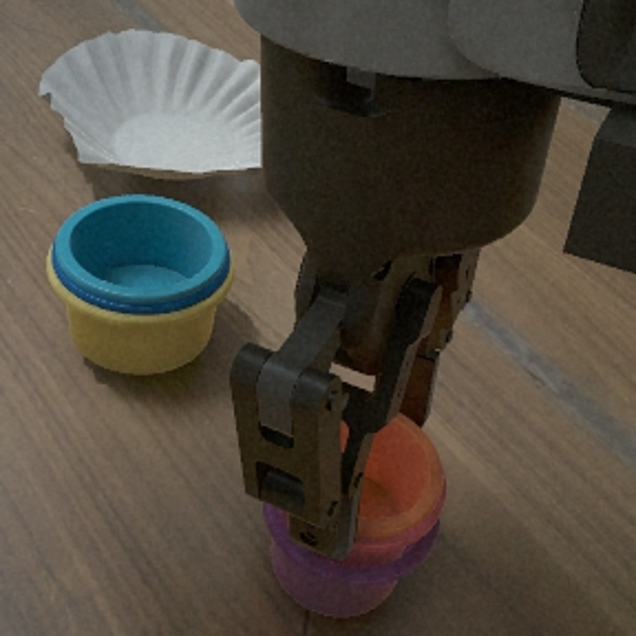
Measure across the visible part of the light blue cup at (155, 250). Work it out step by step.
Physical span ≈ 7.7 cm
Opposite edges: (55, 240), (224, 257)
Span in pixels = √((224 - 55)² + (257 - 240)²) = 170 px
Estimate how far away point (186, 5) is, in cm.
72.1
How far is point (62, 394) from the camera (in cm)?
38.1
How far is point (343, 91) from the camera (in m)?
0.18
